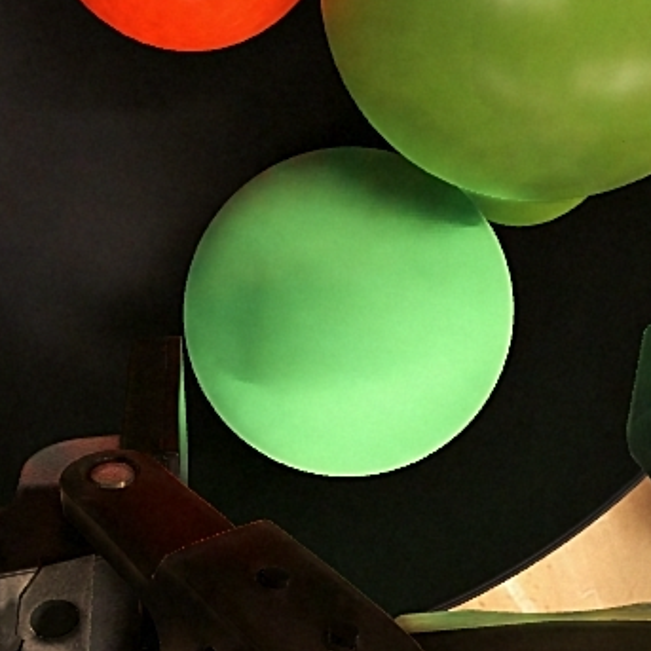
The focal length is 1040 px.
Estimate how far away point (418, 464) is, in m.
0.216
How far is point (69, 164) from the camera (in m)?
0.194
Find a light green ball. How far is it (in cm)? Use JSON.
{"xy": [338, 327], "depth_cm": 16.5}
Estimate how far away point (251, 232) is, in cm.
17.3
